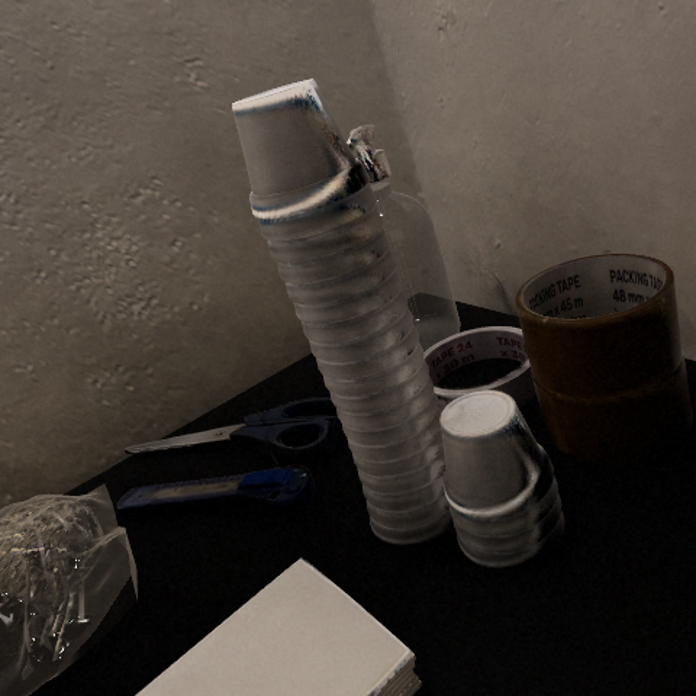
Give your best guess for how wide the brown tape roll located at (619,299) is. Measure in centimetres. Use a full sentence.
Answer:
To fit around the brown tape roll located at (619,299), the fingers should spread 8.1 centimetres.
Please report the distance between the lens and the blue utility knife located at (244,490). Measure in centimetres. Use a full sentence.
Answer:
The camera is separated from the blue utility knife located at (244,490) by 41.5 centimetres.
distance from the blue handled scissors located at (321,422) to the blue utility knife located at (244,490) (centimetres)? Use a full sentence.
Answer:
Between the blue handled scissors located at (321,422) and the blue utility knife located at (244,490), the distance is 7.1 centimetres.
